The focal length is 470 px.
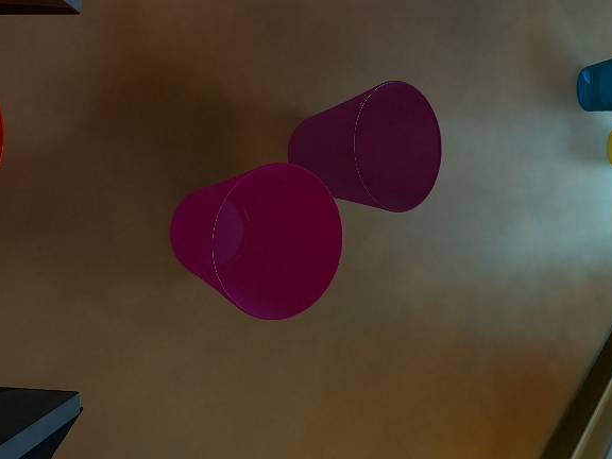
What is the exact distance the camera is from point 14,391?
0.135 meters

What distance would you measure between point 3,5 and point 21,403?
0.350 ft

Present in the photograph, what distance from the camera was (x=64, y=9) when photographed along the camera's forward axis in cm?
12.8

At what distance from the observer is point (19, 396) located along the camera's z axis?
0.132 m

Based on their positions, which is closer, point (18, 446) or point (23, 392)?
point (18, 446)

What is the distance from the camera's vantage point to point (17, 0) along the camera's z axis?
124 mm

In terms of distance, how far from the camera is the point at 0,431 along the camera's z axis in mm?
112

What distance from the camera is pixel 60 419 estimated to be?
0.126 m

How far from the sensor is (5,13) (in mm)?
132

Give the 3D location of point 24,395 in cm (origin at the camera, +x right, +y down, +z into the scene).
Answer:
(-7.8, 4.6, 13.2)

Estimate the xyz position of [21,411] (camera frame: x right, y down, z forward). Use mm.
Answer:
(-73, 47, 122)

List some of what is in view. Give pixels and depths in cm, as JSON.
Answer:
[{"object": "purple plastic cup", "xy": [384, 142], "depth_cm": 33.4}, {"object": "pink plastic cup", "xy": [281, 225], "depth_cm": 29.3}]

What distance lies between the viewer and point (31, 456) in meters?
0.116

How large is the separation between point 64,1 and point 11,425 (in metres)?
0.107

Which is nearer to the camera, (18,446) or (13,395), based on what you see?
(18,446)
